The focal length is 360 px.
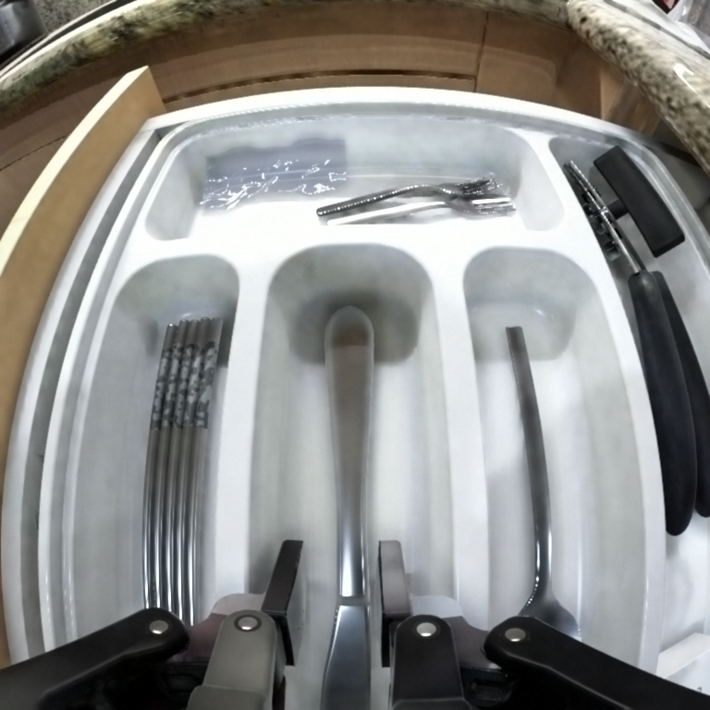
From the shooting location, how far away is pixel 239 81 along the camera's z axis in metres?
0.26

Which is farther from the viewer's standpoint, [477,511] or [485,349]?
[485,349]

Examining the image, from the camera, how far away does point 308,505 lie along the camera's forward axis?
0.393 feet

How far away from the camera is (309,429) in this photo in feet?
0.43

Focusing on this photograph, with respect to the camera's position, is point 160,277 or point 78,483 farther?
point 160,277

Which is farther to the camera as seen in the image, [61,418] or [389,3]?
[389,3]

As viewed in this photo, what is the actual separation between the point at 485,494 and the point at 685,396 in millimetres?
110

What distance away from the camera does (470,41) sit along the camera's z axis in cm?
21.5

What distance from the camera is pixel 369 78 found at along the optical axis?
0.26 m

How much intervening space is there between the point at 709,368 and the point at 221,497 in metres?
0.22

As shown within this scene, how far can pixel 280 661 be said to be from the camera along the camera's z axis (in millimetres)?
60

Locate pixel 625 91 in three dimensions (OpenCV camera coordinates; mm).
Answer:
(196, -191, 158)

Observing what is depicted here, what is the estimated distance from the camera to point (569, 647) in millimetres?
44

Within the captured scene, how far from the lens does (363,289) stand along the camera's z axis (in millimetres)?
146

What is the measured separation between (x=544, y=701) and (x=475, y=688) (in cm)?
1.8

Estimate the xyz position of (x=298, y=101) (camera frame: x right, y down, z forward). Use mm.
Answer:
(-31, -138, 161)

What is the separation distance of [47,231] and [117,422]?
3.55 inches
